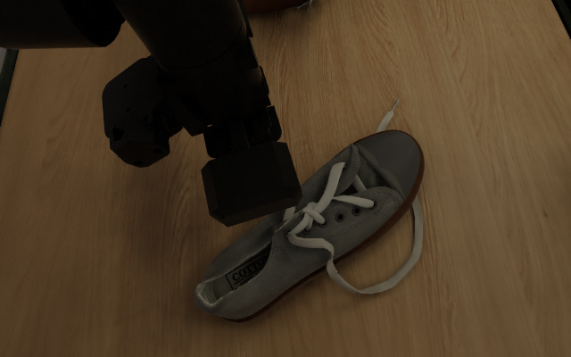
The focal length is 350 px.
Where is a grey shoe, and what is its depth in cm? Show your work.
Position in the image: (362, 170)
Opposite edges: (216, 314), (419, 145)
Span in pixels = sqrt((419 - 216)**2 + (314 - 145)**2) = 264 px
Physical span ~ 23.8 cm
Distance from the camera = focal length * physical span / span in pixels = 350 * 23.8 / 264 = 31.6 cm
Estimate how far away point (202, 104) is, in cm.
22.6
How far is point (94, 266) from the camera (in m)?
0.38
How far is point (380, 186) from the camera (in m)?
0.33
